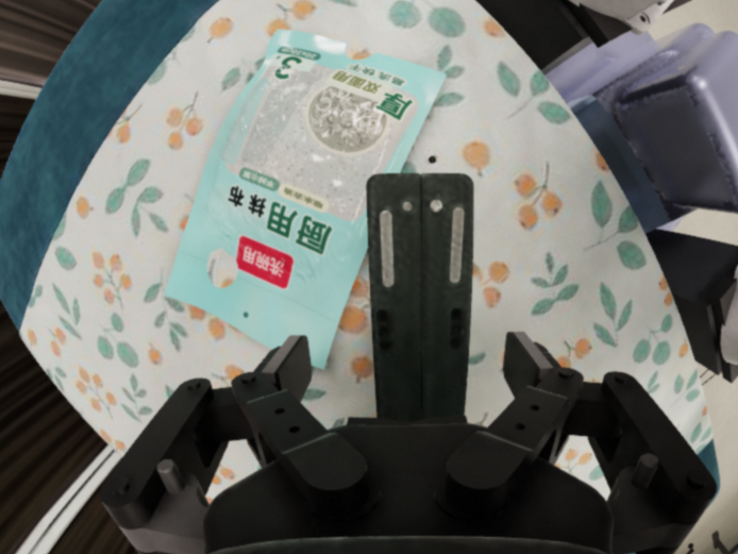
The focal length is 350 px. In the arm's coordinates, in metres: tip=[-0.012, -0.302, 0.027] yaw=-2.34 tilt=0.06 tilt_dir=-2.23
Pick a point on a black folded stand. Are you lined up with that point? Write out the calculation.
Black folded stand: at (402, 233)
Where the gripper would land: (400, 310)
Offset right in the picture ≈ 0.002 m
Offset up in the picture ≈ 0.045 m
Picture right, in the arm's axes = (cos(yaw), sin(yaw)) = (cos(-2.34), sin(-2.34)) = (-0.696, -0.718)
Picture up, in the arm's axes = (-sin(yaw), cos(yaw)) = (0.718, -0.696)
Move = offset right × picture right + offset up × picture up = 0.002 × (-0.696, -0.718) + 0.045 × (0.718, -0.696) = (0.031, -0.033) m
Target = tip + move = (-0.012, -0.302) + (0.031, -0.033) = (0.019, -0.335) m
Distance to move = √(0.031² + (-0.033)²) = 0.045 m
Lined up (within 0.02 m)? 0.045 ≥ 0.02, so no
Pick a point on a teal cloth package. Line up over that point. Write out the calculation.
Teal cloth package: at (301, 173)
Where the gripper would land: (400, 310)
Offset right in the picture ≈ -0.071 m
Offset up in the picture ≈ 0.090 m
Picture right, in the arm's axes = (cos(yaw), sin(yaw)) = (cos(-2.34), sin(-2.34)) = (-0.696, -0.718)
Picture up, in the arm's axes = (-sin(yaw), cos(yaw)) = (0.718, -0.696)
Move = offset right × picture right + offset up × picture up = -0.071 × (-0.696, -0.718) + 0.090 × (0.718, -0.696) = (0.114, -0.012) m
Target = tip + move = (-0.012, -0.302) + (0.114, -0.012) = (0.102, -0.314) m
Distance to move = √(0.114² + (-0.012)²) = 0.115 m
Lined up to begin with (within 0.02 m)? 0.115 ≥ 0.02, so no
